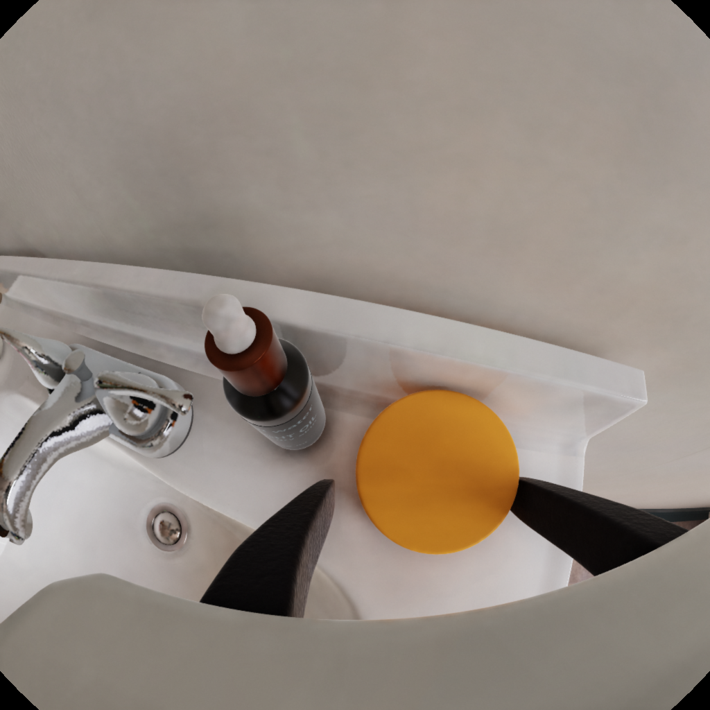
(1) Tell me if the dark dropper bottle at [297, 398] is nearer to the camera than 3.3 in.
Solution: nope
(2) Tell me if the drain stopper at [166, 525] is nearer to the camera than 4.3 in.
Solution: nope
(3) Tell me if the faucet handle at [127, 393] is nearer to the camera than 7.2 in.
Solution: yep
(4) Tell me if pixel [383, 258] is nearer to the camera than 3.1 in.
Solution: nope
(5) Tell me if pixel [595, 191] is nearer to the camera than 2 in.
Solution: nope
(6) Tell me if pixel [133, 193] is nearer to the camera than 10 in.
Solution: yep
